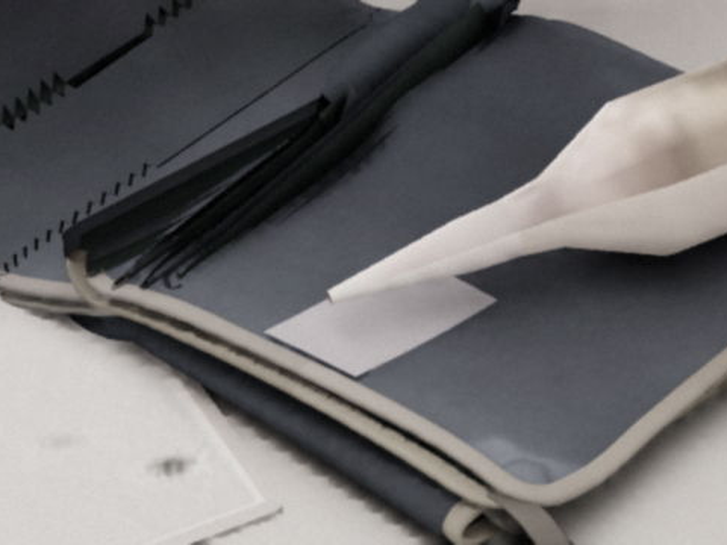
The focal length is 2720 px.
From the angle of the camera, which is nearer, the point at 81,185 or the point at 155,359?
the point at 155,359

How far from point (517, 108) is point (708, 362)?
12.9cm

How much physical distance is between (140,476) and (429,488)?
0.280ft

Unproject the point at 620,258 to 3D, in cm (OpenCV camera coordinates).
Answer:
(6.8, -0.4, 72.3)

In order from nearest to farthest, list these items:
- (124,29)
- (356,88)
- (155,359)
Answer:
(155,359) → (356,88) → (124,29)

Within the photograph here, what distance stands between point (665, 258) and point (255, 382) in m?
0.11

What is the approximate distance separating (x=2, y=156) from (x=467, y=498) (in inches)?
9.66

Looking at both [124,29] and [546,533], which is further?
[124,29]

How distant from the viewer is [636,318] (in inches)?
27.69

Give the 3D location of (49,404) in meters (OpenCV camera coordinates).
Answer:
(-0.085, 0.036, 0.739)

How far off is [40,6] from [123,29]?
28 millimetres

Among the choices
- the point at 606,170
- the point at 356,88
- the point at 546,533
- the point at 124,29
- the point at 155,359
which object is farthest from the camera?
the point at 124,29

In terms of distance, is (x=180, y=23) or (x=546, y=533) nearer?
(x=546, y=533)

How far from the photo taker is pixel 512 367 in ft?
2.26

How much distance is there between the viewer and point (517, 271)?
2.369ft

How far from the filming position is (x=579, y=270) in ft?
2.37

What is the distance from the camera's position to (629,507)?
671 millimetres

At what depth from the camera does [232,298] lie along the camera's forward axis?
2.367ft

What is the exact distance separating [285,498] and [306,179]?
0.375ft

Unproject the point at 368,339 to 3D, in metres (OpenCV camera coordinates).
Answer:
(0.001, 0.017, 0.698)

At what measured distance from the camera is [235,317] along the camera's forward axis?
71.4cm

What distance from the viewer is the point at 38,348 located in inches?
30.03

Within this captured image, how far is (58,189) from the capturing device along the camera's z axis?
32.34 inches
